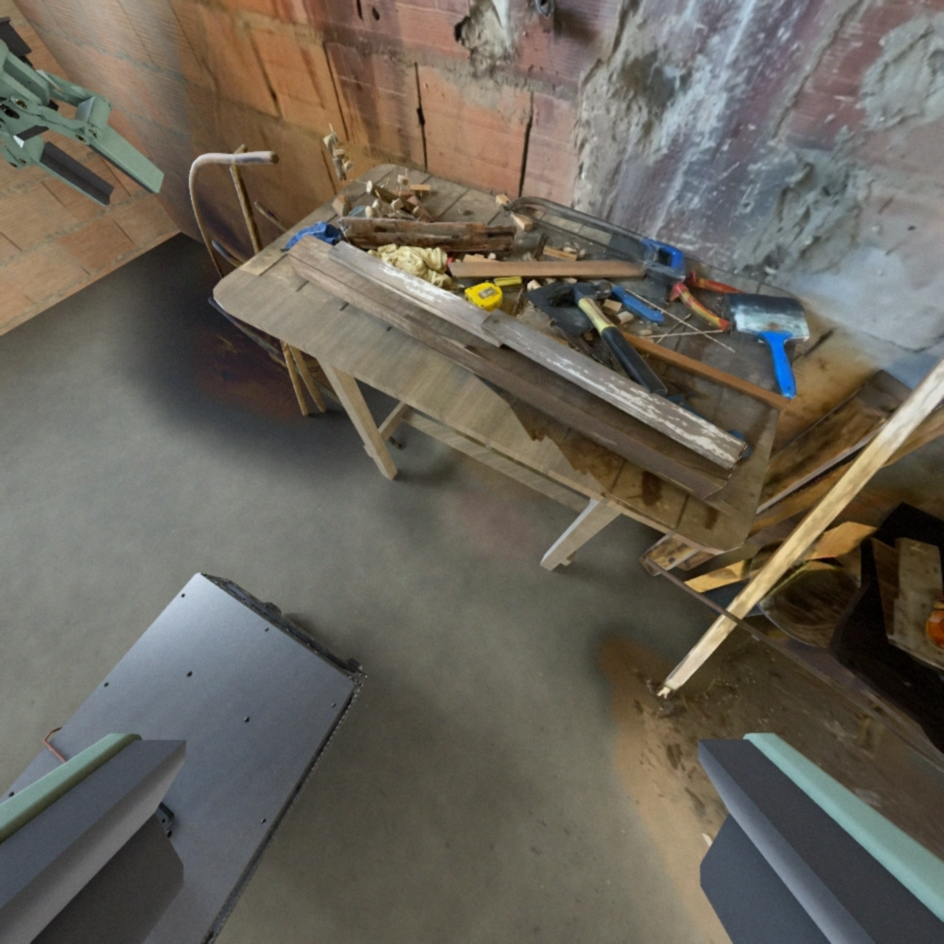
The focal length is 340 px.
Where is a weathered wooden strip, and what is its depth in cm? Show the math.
Pixel: (545, 352)
Edges: (337, 244), (739, 455)
Apparent size = √((739 − 337)² + (455 − 244)²) = 454 px
Real size ≈ 74.5 cm
Distance from the camera = focal length × real size / apparent size = 340 × 74.5 / 454 = 55.8 cm
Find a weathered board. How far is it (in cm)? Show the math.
Pixel: (383, 307)
Edges: (293, 264), (730, 474)
Apparent size = √((730 − 293)² + (474 − 264)²) = 485 px
Real size ≈ 82.9 cm
Distance from the camera = focal length × real size / apparent size = 340 × 82.9 / 485 = 58.1 cm
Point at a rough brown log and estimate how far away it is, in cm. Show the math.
Pixel: (434, 233)
Edges: (344, 233), (514, 240)
Apparent size = √((514 − 344)² + (240 − 233)²) = 170 px
Real size ≈ 33.9 cm
Distance from the camera = focal length × real size / apparent size = 340 × 33.9 / 170 = 67.8 cm
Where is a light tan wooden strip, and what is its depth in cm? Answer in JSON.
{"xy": [845, 482], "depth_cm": 69.4}
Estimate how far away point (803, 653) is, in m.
1.119
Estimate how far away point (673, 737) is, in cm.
106.5
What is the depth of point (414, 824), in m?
0.980
